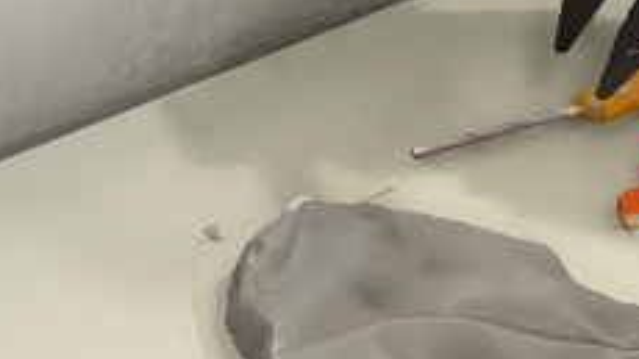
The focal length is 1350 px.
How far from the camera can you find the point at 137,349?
543 millimetres

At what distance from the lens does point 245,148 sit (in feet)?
2.076

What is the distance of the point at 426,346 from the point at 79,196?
18.5 cm

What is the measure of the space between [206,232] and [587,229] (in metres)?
0.167

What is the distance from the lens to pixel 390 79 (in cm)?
67.3

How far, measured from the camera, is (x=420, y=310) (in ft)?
1.730

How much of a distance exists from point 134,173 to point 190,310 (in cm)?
8.8

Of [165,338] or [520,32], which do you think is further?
[520,32]

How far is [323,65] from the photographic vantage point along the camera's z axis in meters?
0.680

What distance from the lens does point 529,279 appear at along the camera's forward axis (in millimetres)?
539

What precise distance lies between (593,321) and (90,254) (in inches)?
8.32

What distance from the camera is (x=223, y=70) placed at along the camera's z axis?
0.688m

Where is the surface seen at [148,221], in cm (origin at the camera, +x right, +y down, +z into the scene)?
(-7.3, 1.8, 59.7)

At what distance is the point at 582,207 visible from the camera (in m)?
0.605

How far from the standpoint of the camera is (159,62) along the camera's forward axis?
65.9 centimetres

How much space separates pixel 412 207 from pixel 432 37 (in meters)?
0.129

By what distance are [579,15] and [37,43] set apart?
24.3cm

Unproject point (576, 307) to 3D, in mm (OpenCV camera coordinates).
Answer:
(103, 51, 536)

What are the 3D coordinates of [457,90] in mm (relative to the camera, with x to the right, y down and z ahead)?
(68, -44, 667)
